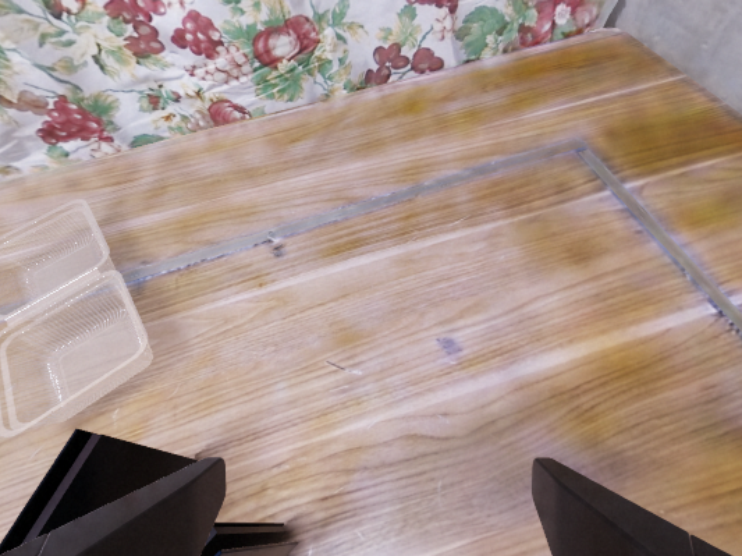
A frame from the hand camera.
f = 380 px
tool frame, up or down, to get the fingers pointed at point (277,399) Down.
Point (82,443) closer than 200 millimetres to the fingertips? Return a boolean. False
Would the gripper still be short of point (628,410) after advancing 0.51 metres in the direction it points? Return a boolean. False
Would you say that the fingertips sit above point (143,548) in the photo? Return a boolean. True.
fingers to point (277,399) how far Approximately 30.0 centimetres.
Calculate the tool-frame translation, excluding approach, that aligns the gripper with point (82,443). 19.3 centimetres to the left; 6.7 centimetres down.
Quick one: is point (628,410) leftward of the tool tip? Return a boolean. False
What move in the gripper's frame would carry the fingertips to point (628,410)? 20.6 centimetres to the right; 8.7 centimetres down; 23.0 centimetres forward.
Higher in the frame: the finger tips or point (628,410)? Point (628,410).
